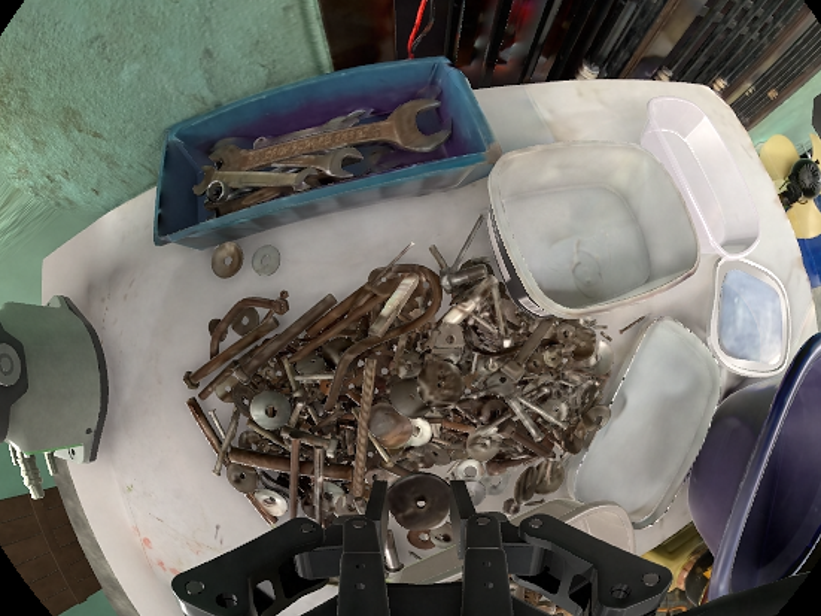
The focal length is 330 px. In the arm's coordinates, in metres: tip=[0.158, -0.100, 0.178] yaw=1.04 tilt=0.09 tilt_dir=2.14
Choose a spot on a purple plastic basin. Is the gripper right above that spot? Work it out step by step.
Purple plastic basin: at (736, 481)
Where the gripper would land: (412, 444)
Error right in the picture ≈ 0.267 m
Error up in the picture ≈ -0.054 m
Picture right, in the arm's axes = (cos(yaw), sin(yaw)) = (cos(1.04), sin(1.04)) = (0.506, 0.862)
Picture up, in the arm's axes = (-sin(yaw), cos(yaw)) = (-0.862, 0.506)
Move = error right × picture right + error up × picture up = 0.267 × (0.506, 0.862) + (-0.054) × (-0.862, 0.506) = (0.182, 0.203) m
Goal = tip + move = (0.158, -0.100) + (0.182, 0.203) = (0.340, 0.103) m
Length of the move = √(0.182² + 0.203²) = 0.273 m
Lined up (within 0.02 m)? 0.273 ≥ 0.02, so no
